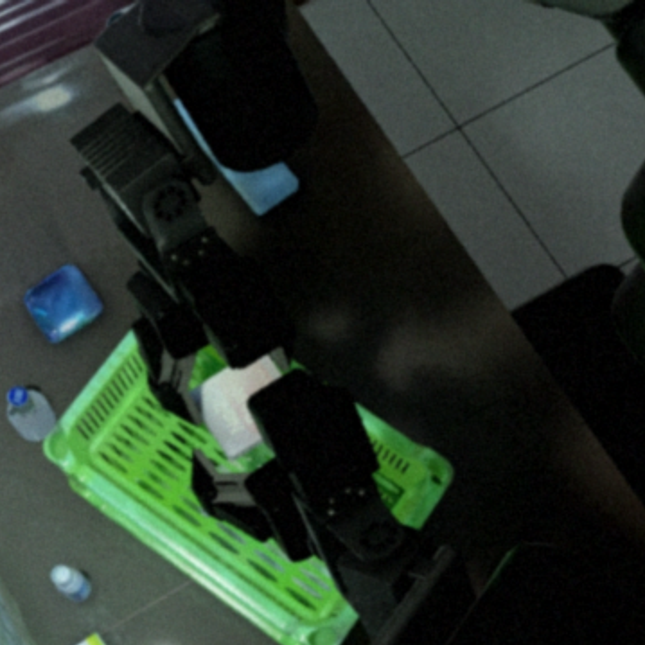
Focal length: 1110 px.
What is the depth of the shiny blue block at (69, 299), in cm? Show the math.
Physical size ≈ 6.9 cm
Edge pixels: (36, 322), (89, 286)
Apparent size = √((89 - 36)² + (322 - 286)²) = 64 px
Distance = focal length × physical size / apparent size = 1110 × 6.9 / 64 = 119.7 cm
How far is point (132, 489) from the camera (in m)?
0.993
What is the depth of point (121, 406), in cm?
101.4
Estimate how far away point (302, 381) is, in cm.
65.5
